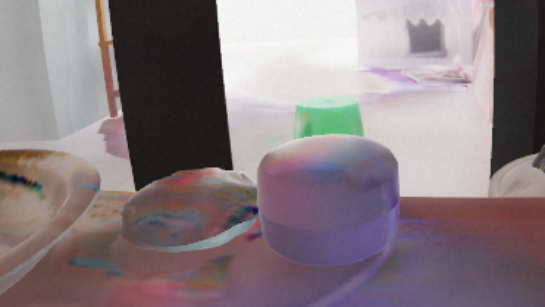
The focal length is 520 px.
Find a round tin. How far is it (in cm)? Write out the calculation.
Pixel: (313, 216)
Opposite edges: (257, 200), (399, 200)
Apparent size = 399 - 257 = 142 px
Real size ~ 6.0 cm
Distance from the camera = focal length * real size / apparent size = 520 * 6.0 / 142 = 22.0 cm
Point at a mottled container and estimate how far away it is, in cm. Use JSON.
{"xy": [218, 199], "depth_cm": 24.2}
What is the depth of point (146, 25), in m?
0.63
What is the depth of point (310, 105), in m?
1.75
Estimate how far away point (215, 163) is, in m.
0.71
